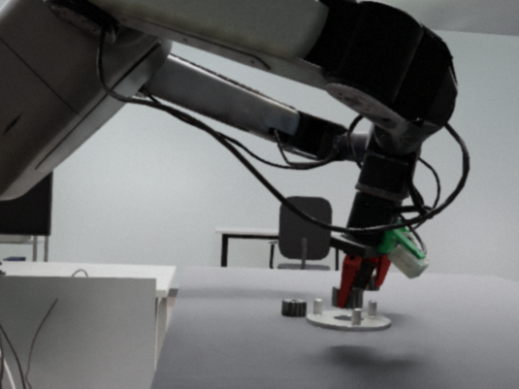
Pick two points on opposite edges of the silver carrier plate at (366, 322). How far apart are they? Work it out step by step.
Physical size ≈ 12.6 cm
Edge pixels: (307, 314), (381, 316)
Apparent size = sqrt((381 - 307)^2 + (316 - 314)^2) = 74 px
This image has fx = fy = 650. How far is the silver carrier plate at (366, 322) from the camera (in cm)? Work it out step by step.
Depth = focal length * physical size / apparent size = 650 * 12.6 / 74 = 110.7 cm
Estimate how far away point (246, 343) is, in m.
0.89
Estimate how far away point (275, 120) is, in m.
1.30
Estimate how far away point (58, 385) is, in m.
2.00
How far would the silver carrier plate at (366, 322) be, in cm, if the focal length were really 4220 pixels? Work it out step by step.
Depth = focal length * physical size / apparent size = 4220 * 12.6 / 74 = 718.5 cm
